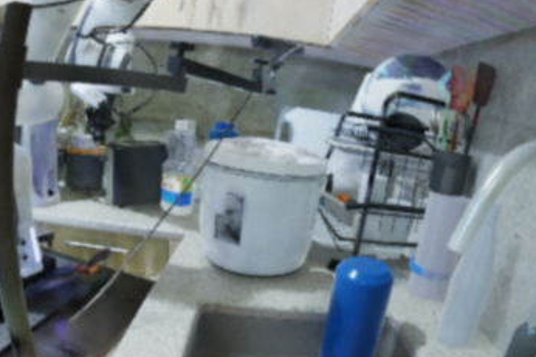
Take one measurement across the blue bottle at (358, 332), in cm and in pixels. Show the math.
Physical span ≈ 8.8 cm
Endpoints: (325, 324), (379, 337)
Span in the image = √((379 - 325)² + (337 - 324)²) = 56 px
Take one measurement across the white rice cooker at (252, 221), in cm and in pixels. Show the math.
Physical span ≈ 28.5 cm
Endpoints: (240, 274), (273, 140)
Span in the image = √((273 - 240)² + (274 - 140)²) = 138 px
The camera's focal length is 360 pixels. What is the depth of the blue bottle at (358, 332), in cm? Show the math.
Distance from the camera = focal length × physical span / span in the image = 360 × 8.8 / 56 = 56.6 cm
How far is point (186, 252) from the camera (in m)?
0.79
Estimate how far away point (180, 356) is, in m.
0.45
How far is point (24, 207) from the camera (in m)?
0.54
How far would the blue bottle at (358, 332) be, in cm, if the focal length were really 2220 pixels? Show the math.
Distance from the camera = focal length × physical span / span in the image = 2220 × 8.8 / 56 = 348.9 cm
